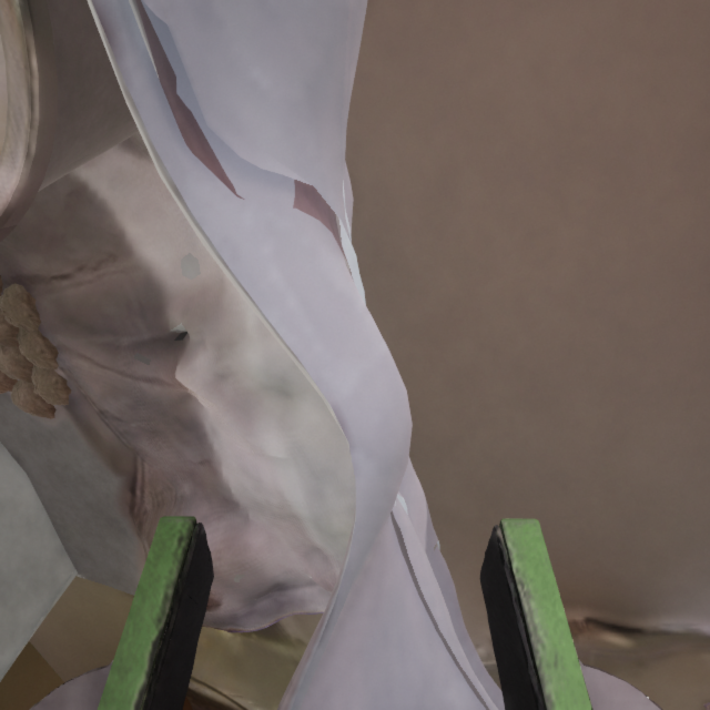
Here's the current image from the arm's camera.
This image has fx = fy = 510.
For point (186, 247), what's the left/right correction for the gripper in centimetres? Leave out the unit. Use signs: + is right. -14.5
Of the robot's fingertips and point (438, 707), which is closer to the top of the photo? the robot's fingertips
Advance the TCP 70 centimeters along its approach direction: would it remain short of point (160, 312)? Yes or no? no
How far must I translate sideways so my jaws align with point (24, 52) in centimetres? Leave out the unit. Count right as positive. -12.8
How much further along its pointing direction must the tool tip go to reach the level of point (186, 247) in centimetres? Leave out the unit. 34.6
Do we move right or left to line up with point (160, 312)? left
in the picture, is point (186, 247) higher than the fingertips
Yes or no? yes
